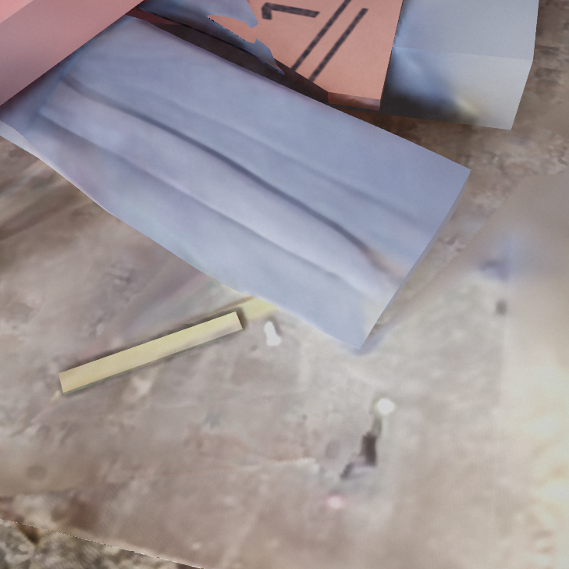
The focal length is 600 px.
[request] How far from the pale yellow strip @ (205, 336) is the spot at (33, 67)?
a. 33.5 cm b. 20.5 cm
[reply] a
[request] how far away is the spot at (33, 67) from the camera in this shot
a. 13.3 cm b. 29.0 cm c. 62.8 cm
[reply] c
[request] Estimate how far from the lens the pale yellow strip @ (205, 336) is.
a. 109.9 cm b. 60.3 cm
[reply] b
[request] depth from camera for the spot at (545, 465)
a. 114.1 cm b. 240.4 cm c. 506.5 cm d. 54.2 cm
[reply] d
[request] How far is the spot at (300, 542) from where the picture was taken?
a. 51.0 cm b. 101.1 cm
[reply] a
